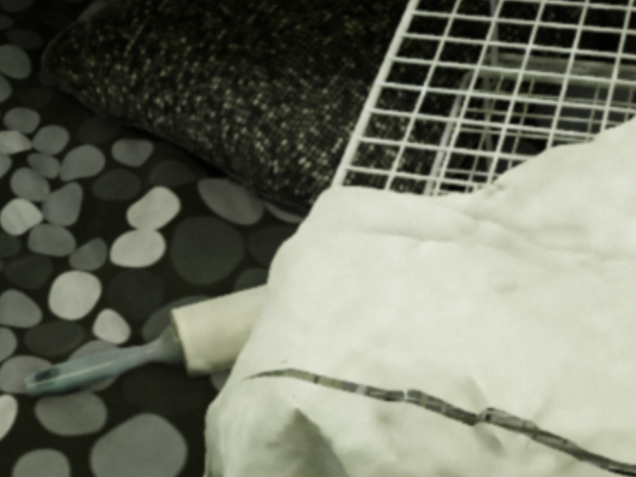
The estimated depth of the spot at pixel <602, 162> from the camera is seven hundred fourteen millimetres.
Depth comparison of the spot at pixel <49, 142> and the off-white cloth seen at <611, 359>: the farther is the spot at pixel <49, 142>.
Comparing the lint roller seen at <202, 340> and the wire shelf seen at <390, 61>, the smaller distance from the camera belongs to the wire shelf.
The real-world distance between the lint roller seen at <202, 340> and the spot at pixel <233, 40> is approximately three hundred twenty-eight millimetres.
Along the camera's viewing axis, the spot at pixel <452, 214> is six hundred seventy-eight millimetres out.
distance from the wire shelf seen at <390, 61> to the off-white cloth seen at <611, 359> is roughly two hundred ninety-three millimetres
Relative to the camera, the spot at pixel <169, 245> sits at a depth of one thousand one hundred ninety-three millimetres.
The spot at pixel <169, 245> lies at a distance from the spot at pixel <290, 128> of about one hundred fifty-four millimetres.
